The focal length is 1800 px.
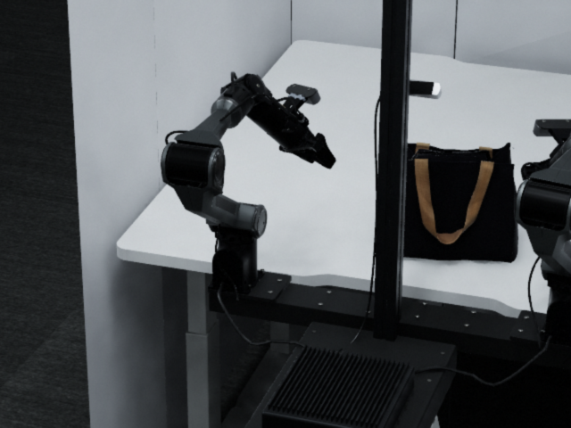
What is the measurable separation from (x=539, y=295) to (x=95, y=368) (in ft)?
2.928

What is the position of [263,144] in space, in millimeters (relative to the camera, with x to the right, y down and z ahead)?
(-48, -152, 3966)

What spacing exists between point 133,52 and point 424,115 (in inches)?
33.22

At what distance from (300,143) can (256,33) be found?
1.055 m

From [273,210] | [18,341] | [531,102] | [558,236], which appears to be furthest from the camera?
[18,341]

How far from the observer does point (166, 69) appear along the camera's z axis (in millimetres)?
3738

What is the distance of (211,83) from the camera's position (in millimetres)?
4028

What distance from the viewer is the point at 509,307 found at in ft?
10.908

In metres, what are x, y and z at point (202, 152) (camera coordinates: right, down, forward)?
(-0.137, -0.103, 2.998)

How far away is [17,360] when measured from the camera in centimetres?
457.8

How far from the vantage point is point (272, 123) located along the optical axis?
10.639 feet

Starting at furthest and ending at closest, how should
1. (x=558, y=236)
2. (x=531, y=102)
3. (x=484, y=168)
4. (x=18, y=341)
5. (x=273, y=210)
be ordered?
(x=18, y=341) > (x=531, y=102) > (x=273, y=210) > (x=484, y=168) > (x=558, y=236)

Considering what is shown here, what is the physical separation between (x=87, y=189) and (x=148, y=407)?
696 millimetres

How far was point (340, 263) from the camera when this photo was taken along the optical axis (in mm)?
3472

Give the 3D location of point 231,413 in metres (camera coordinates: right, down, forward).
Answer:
(-0.129, 0.476, 4.306)

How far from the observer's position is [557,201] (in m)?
2.828

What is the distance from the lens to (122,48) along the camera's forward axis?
3486 millimetres

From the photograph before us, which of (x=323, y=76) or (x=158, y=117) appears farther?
(x=323, y=76)

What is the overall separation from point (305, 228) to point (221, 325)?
809mm

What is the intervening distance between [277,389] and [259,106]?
539 millimetres

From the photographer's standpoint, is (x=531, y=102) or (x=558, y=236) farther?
(x=531, y=102)

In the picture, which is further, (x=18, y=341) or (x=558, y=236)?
(x=18, y=341)

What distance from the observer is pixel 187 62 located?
12.655 feet
